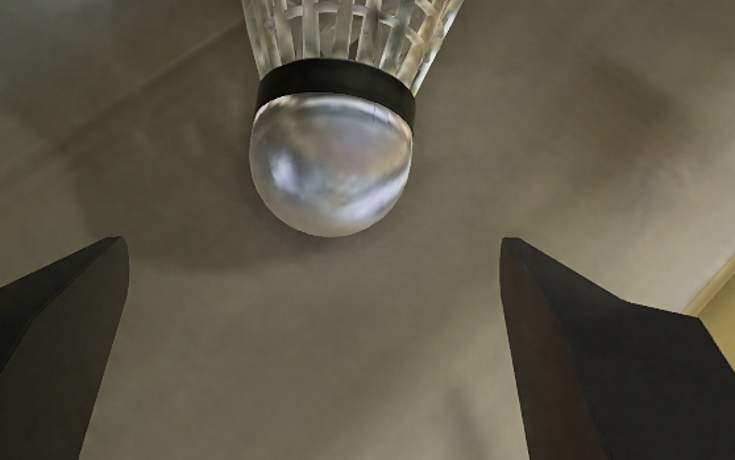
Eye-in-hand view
### With the spot at (586, 429) as zero, what's the depth of the spot at (177, 132)? [m] Answer in a sentence.
The additional distance from the camera to the spot at (177, 132), beyond the spot at (586, 429), is 0.119 metres.

### Let me know the depth of the white shuttlecock at (352, 129). [m] Answer in a sentence.
Looking through the camera, the white shuttlecock at (352, 129) is about 0.158 metres away.

### Which one is closer up, the spot at (316, 269) or the spot at (41, 13)? Answer in a sentence.
From the camera's viewpoint, the closer of the spot at (316, 269) and the spot at (41, 13) is the spot at (316, 269).

